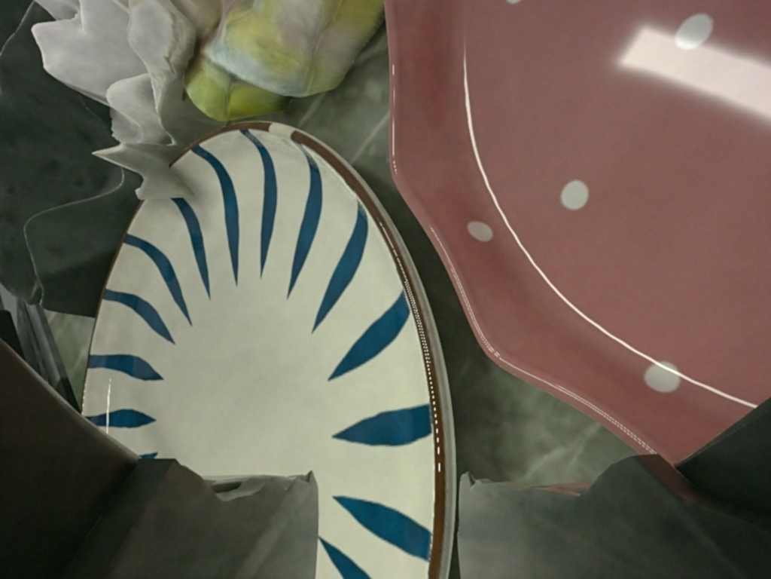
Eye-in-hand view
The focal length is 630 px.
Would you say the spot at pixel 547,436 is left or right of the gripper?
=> That's right.
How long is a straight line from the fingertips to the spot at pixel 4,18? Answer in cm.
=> Distance is 34.1 centimeters.
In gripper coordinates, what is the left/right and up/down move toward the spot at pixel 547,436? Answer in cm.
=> Go 3.4 centimeters right and 2.1 centimeters down.
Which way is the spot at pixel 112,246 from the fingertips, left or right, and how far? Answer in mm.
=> Approximately 115 millimeters left.
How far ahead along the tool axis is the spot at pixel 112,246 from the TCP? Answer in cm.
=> About 16.6 centimeters along the axis.
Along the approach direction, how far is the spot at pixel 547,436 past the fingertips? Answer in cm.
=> That'd be 2.9 centimeters.
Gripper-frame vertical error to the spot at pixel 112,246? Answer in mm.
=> Shift 31 millimeters down.
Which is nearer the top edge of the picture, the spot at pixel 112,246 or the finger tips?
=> The spot at pixel 112,246 is nearer the top of the picture than the finger tips.
